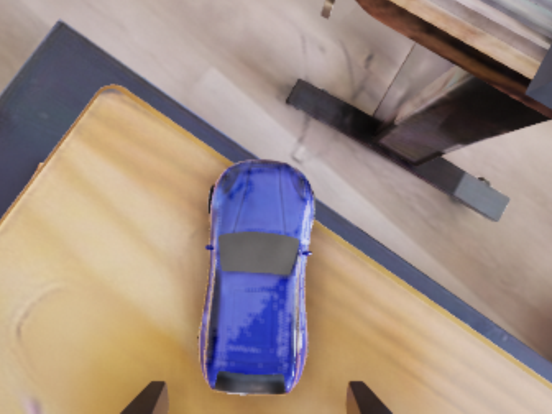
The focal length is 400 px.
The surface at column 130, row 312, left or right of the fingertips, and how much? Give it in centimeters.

4.2 cm to the left

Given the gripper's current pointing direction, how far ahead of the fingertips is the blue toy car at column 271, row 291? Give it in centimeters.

1.0 cm

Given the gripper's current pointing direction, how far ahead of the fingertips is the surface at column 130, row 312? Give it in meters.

0.025 m

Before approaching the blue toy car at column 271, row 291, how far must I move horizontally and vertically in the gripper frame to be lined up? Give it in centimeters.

0.4 cm to the right and 2.5 cm up

